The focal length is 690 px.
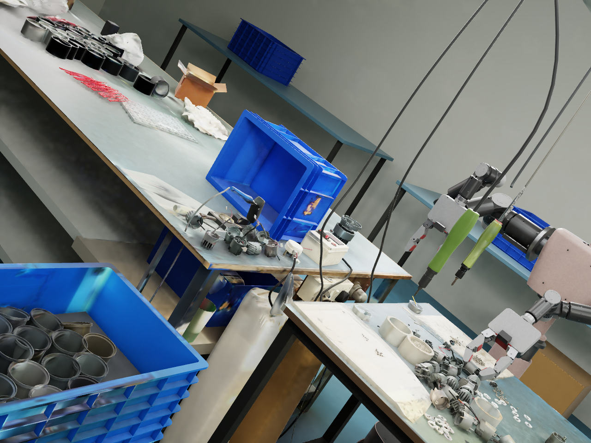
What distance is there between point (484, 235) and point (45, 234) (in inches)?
71.77

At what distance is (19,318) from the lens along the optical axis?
5.625 feet

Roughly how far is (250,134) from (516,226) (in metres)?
1.140

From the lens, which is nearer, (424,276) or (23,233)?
(424,276)

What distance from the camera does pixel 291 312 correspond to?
1919 mm

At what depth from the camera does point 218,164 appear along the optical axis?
258.0cm

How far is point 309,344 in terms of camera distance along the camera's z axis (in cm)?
190.7

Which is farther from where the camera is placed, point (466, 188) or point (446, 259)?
point (466, 188)

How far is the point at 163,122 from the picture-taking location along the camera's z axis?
9.637 ft

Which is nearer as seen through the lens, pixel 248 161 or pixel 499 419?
pixel 499 419

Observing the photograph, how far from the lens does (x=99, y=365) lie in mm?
1757

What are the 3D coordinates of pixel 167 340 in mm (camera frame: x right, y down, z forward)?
(-349, 324, 1876)

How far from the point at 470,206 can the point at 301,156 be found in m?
0.814

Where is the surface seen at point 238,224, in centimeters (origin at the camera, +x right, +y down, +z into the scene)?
(-18.9, 1.2, 230.5)

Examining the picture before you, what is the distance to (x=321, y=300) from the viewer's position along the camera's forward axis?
2387 mm

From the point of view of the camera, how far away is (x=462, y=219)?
1815 mm

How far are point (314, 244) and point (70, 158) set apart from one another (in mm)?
1238
